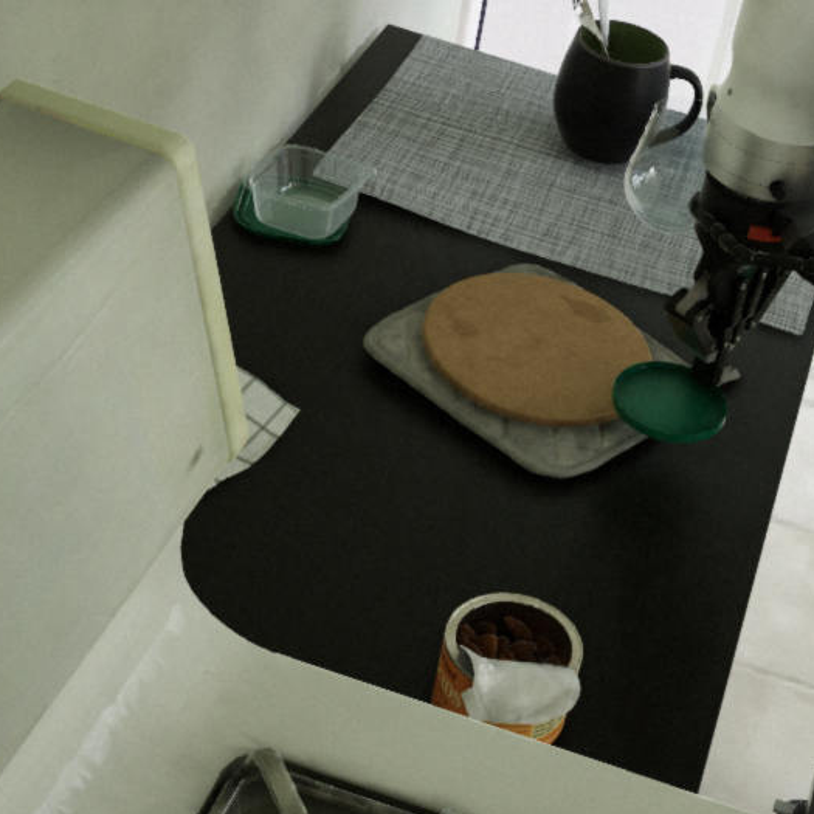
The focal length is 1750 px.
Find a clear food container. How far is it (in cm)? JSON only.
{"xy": [331, 182], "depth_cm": 148.5}
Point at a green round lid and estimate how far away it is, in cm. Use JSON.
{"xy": [658, 403], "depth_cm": 130.9}
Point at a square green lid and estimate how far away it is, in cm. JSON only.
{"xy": [247, 213], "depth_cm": 145.7}
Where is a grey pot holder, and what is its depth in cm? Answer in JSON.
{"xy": [582, 442], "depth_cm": 130.9}
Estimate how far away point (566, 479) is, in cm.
129.0
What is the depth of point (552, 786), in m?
0.841
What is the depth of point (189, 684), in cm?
83.1
